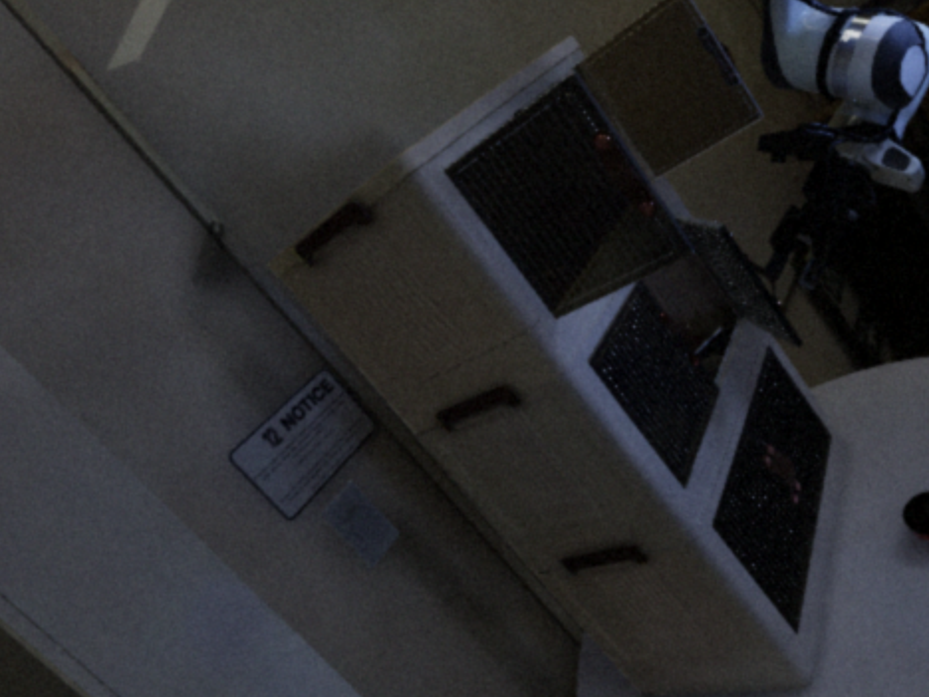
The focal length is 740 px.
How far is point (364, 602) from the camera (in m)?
1.08
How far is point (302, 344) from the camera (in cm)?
114.3
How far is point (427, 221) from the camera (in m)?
0.77
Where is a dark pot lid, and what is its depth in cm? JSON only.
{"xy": [924, 505], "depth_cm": 100.9}
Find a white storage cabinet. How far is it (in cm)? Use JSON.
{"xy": [765, 626], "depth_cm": 92.1}
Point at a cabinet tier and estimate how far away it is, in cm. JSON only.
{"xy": [590, 181], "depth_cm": 71.9}
